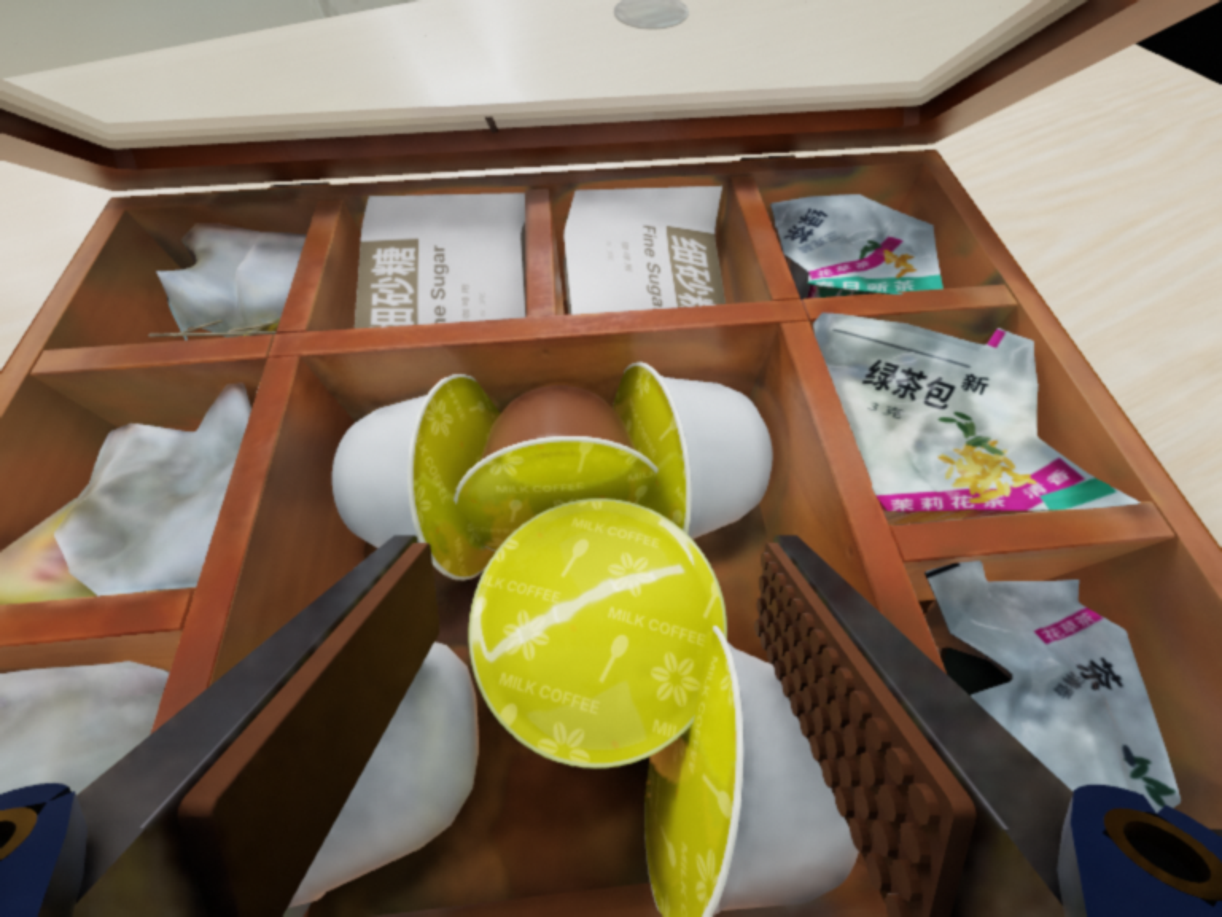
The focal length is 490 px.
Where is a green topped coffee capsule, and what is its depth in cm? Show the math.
Location: (595, 581)
Opposite edges: (544, 757), (644, 506)
Size in pixels = sqrt((644 - 544)^2 + (757 - 506)^2) = 270 px
Actual size ≈ 5.4 cm
Depth = focal length * actual size / size in pixels = 490 * 5.4 / 270 = 9.8 cm
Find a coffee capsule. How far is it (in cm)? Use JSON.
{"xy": [719, 456], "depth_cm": 11.4}
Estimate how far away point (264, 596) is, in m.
0.100
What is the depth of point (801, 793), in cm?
8.1
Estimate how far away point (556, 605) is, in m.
0.101
